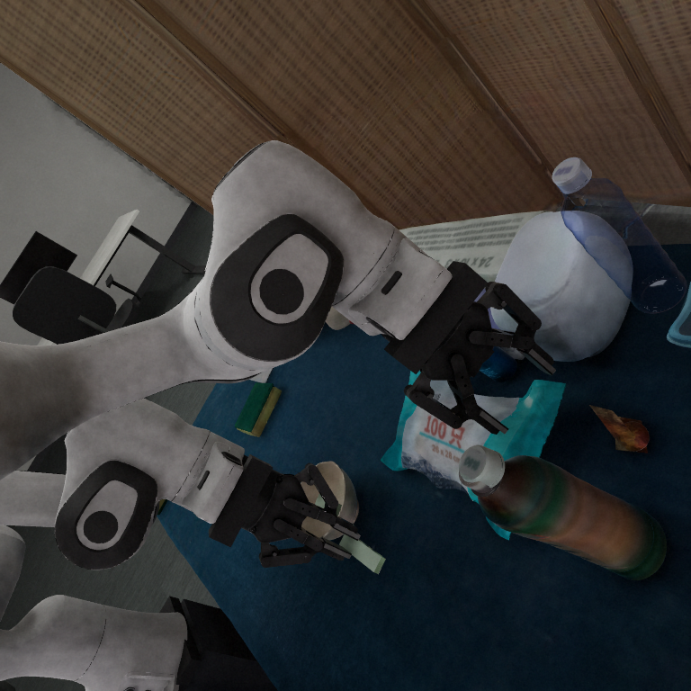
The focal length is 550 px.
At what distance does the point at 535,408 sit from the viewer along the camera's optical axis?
60.5cm

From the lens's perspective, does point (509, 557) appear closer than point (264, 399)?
Yes

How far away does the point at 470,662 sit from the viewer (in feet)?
1.861

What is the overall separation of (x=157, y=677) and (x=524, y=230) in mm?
871

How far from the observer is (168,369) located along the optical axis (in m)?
0.467

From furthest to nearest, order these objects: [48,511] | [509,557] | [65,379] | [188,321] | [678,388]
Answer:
1. [48,511]
2. [509,557]
3. [678,388]
4. [188,321]
5. [65,379]

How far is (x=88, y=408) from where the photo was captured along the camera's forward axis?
423mm

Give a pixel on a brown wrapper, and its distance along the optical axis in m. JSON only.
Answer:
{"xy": [623, 434], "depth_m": 0.550}

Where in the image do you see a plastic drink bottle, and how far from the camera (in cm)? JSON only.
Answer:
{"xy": [572, 507], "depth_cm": 40.8}

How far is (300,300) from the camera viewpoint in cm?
39.0

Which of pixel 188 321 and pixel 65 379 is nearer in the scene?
pixel 65 379

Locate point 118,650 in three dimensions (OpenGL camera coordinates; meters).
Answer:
(-0.357, -0.480, -0.859)

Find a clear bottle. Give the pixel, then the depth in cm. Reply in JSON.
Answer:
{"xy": [591, 210], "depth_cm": 50.0}

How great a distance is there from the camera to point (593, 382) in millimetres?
621

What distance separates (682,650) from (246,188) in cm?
50.5

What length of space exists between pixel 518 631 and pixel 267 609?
0.429 m

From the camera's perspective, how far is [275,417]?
1.102 metres

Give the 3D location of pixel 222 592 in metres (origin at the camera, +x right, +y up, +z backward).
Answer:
(-0.212, -0.426, -0.944)

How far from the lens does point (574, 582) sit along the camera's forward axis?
20.89 inches

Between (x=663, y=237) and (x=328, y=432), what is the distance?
1.202m
